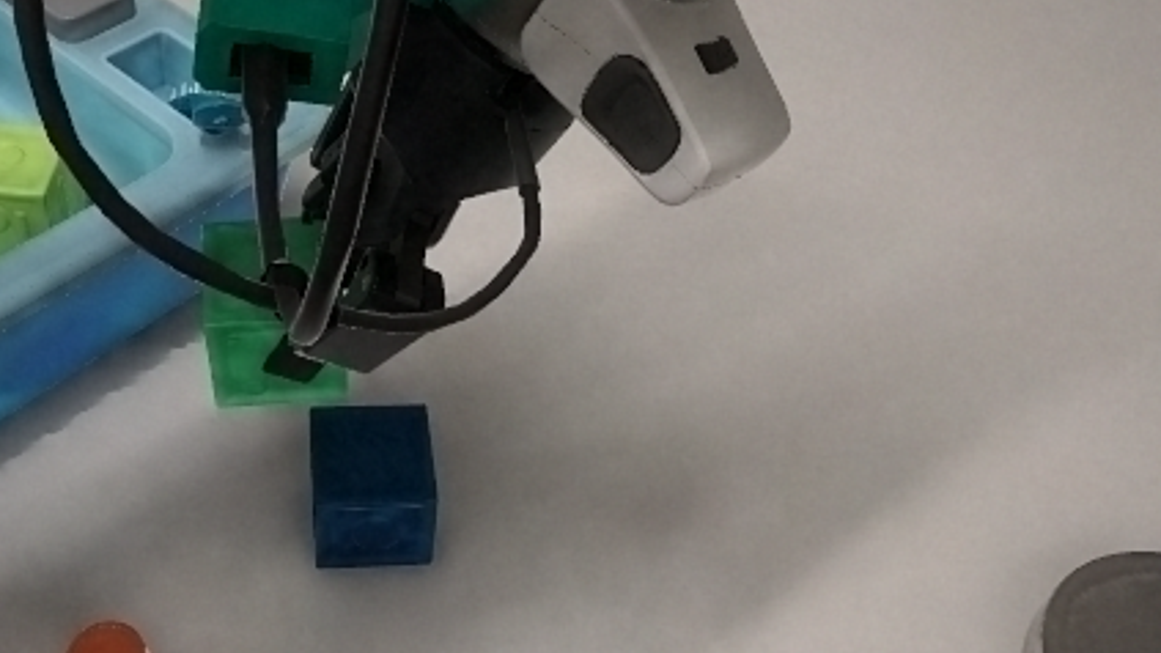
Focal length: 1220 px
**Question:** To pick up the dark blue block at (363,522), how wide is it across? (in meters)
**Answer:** 0.05 meters

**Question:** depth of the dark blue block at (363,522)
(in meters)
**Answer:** 0.54 meters

